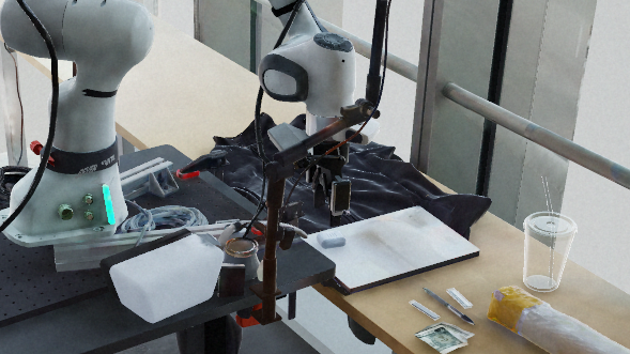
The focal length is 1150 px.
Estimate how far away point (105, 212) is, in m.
1.942
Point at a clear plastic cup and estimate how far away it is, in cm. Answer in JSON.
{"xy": [540, 267], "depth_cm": 207.5}
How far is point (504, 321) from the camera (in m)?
1.983
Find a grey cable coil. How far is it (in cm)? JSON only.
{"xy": [151, 214], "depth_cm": 204.3}
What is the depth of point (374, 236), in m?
2.246
